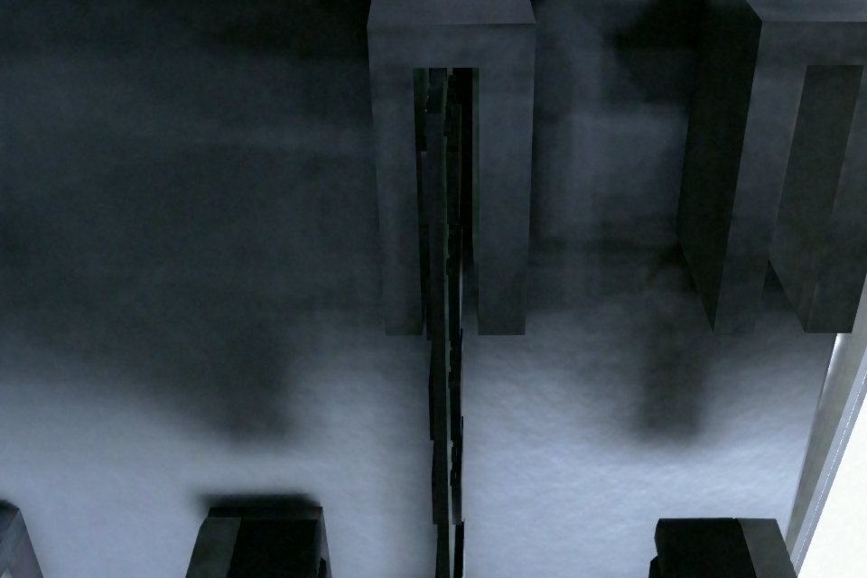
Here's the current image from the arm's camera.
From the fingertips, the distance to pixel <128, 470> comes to 57 millimeters.
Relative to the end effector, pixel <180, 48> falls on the left.
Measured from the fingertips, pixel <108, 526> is 64 millimeters away.
